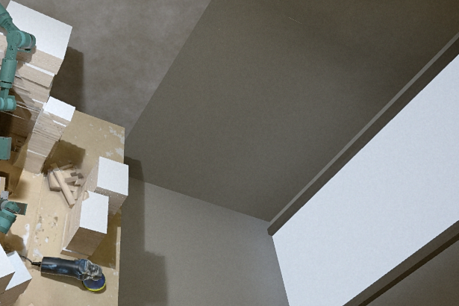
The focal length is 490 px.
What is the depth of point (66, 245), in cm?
209.2
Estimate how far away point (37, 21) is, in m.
2.295
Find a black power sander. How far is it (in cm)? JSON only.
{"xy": [54, 264], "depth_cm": 196.7}
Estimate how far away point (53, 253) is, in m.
2.085
